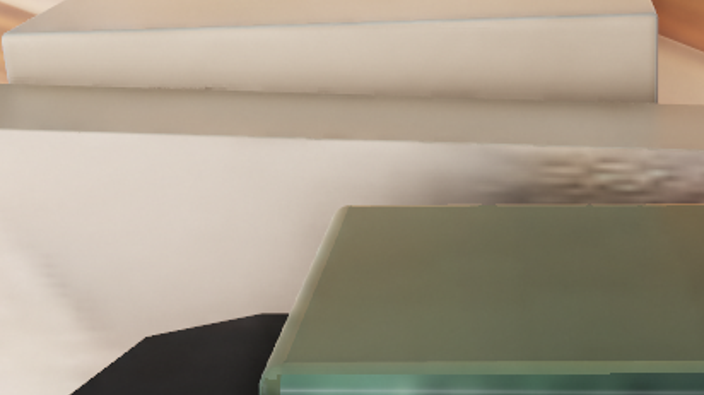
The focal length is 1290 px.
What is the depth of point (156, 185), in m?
0.107
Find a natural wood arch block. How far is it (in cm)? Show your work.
Pixel: (614, 23)
Endpoints: (37, 14), (657, 33)
Size in pixels = sqrt((657 - 37)^2 + (33 - 14)^2) = 620 px
True size ≈ 6.0 cm
Depth = focal length * true size / size in pixels = 1290 * 6.0 / 620 = 12.5 cm
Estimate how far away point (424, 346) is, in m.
0.070
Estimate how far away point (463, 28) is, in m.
0.118
